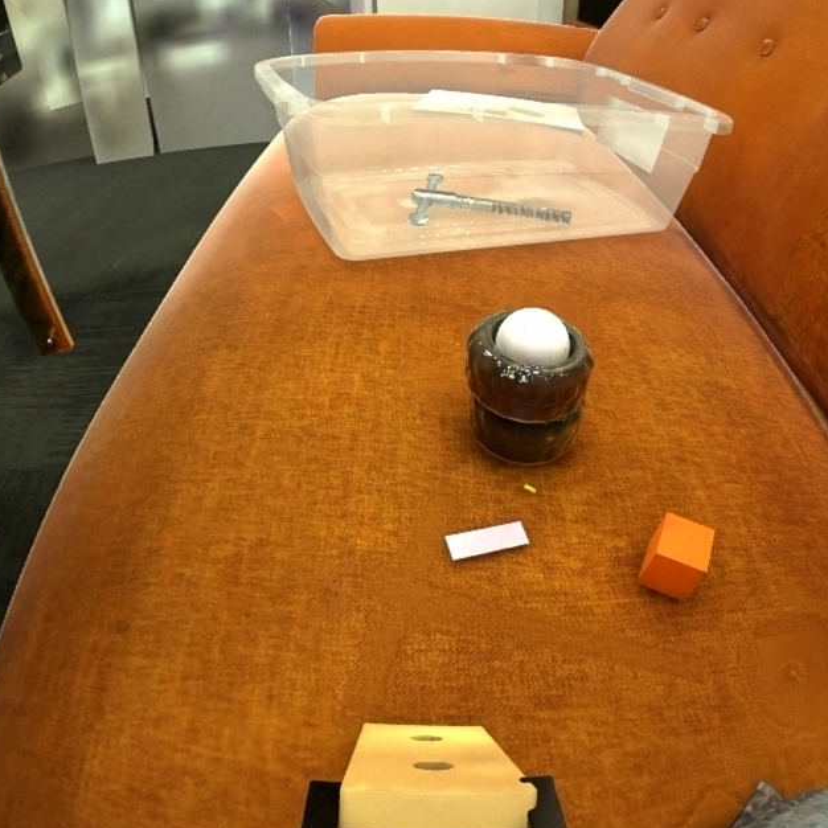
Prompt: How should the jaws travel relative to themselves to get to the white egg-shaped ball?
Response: right 5 cm, up 9 cm, forward 17 cm

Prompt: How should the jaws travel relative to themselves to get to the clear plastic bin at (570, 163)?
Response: right 12 cm, up 21 cm, forward 35 cm

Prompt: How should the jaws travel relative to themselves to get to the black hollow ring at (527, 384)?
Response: right 5 cm, up 7 cm, forward 16 cm

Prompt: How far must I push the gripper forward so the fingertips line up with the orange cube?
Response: 12 cm

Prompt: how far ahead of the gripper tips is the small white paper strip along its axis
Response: 15 cm

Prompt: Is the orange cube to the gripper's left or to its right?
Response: right

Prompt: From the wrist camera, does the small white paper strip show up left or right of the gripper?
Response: right

